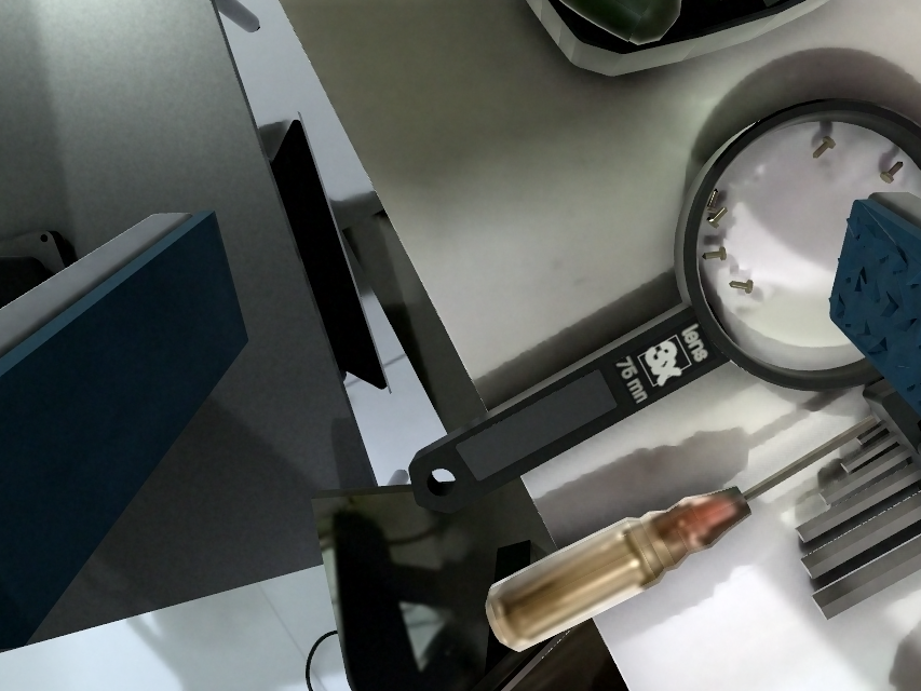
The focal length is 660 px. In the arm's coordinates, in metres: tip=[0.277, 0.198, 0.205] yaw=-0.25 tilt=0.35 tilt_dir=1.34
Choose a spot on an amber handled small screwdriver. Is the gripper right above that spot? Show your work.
Amber handled small screwdriver: pixel (540, 611)
Going straight down, the gripper lands at: (531, 254)
Gap right in the image ≈ -0.001 m
Gap up in the image ≈ -0.106 m
Image right, in the arm's axes = (cos(yaw), sin(yaw)) = (cos(-0.25), sin(-0.25)) = (0.969, -0.247)
Image up, in the arm's axes = (-sin(yaw), cos(yaw)) = (0.247, 0.969)
Move = gap right · image right + gap up · image up = -0.001 · (0.969, -0.247) + (-0.106) · (0.247, 0.969) = (-0.027, -0.102) m
Goal = tip + move = (0.277, 0.198) + (-0.027, -0.102) = (0.250, 0.096) m
Distance to move = √((-0.027)² + (-0.102)²) = 0.106 m
Lined up (within 0.02 m)? 0.106 ≥ 0.02, so no
